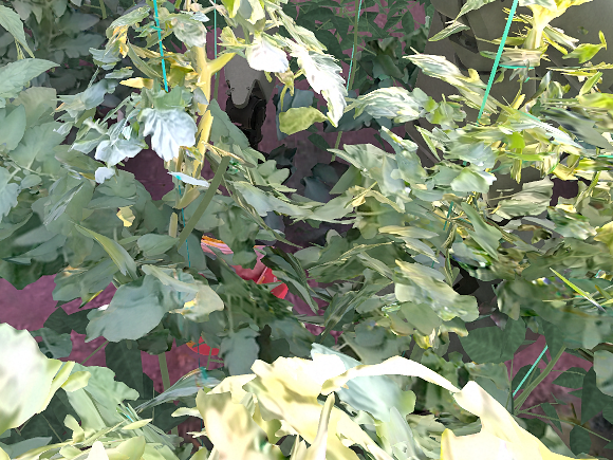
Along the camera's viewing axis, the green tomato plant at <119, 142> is 27.7 inches out.
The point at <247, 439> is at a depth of 17.5 inches.
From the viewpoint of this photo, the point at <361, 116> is 67.4 inches away.
